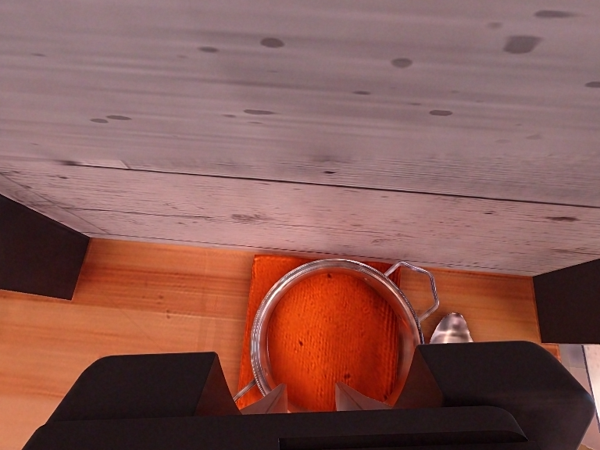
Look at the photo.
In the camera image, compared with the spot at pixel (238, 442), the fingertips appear higher.
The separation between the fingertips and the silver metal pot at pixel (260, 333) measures 5.0 cm.
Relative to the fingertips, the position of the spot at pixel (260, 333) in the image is higher.
